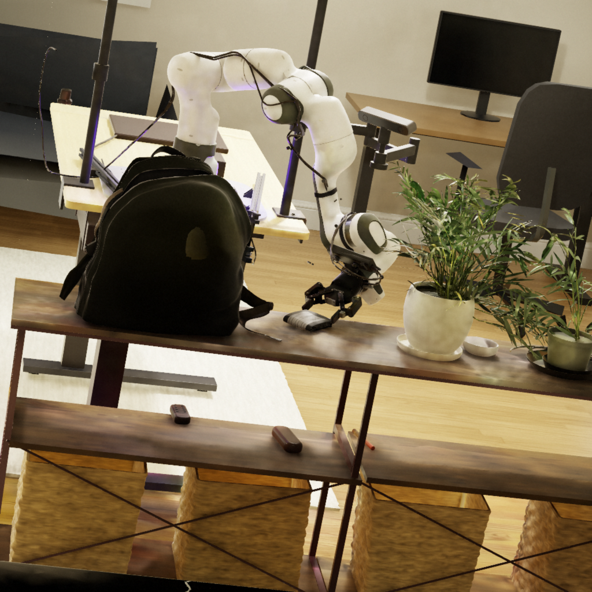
Looking through the camera, the black backpack at (x=187, y=282) is about 4.14 metres away.
Looking through the camera, the white pot saucer at (x=403, y=341) is about 4.47 metres away.
Looking through the camera, the green plant at (x=440, y=328) is about 4.34 metres away.
Looking through the camera, the small potted plant at (x=566, y=349) is about 4.39 metres away.
Looking through the camera, pixel (x=263, y=490) is about 4.37 metres away.
Looking through the camera, the brown rounded block at (x=278, y=433) is about 4.50 metres away.
In this image, the depth of the small white bowl at (x=484, y=345) is roughly 4.54 metres.
Seen from the camera, pixel (x=11, y=528) lies at a depth of 4.59 metres.
